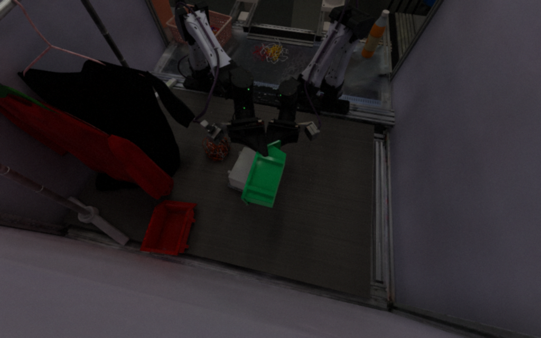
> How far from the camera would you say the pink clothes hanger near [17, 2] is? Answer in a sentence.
I'd estimate 43.9 centimeters.
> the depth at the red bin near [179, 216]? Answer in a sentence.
The depth is 78.7 centimeters.
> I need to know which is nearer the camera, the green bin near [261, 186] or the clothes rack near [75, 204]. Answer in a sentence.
The green bin is nearer.
